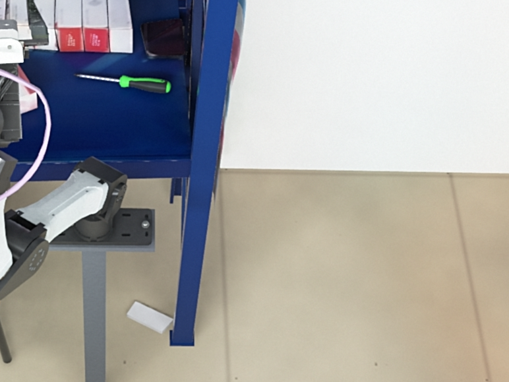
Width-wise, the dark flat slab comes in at 0.08 m.
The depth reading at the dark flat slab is 2.31 m.
